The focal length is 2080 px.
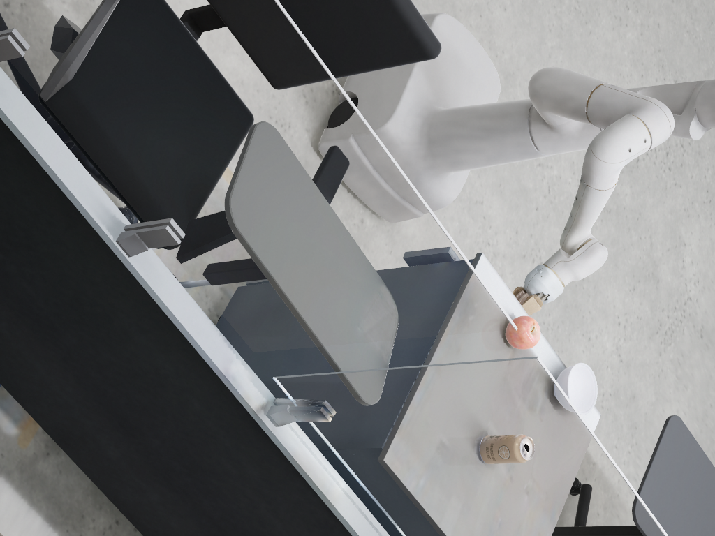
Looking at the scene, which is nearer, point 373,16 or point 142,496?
point 373,16

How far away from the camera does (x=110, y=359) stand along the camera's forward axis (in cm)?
446.6

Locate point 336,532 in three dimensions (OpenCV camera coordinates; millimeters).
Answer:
(-48, 592, 4641)

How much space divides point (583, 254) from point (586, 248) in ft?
0.06

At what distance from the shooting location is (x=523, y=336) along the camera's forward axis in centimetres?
490.1

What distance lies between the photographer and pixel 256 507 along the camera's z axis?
4.70 metres

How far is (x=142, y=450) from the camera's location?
4.72 m

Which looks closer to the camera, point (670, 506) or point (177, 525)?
point (177, 525)

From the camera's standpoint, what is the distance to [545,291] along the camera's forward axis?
5171 millimetres

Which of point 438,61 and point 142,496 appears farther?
point 438,61

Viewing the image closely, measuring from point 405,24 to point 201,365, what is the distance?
87.2 centimetres

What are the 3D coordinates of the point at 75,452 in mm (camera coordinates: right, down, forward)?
(-661, 432, 4862)

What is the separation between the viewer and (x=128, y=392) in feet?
14.91

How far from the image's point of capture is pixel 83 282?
4.27m

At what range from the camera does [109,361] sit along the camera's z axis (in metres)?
4.47

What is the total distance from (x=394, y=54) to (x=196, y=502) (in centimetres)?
112.8

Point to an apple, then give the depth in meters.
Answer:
[528,326], 4.907 meters

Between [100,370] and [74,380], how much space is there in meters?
0.11
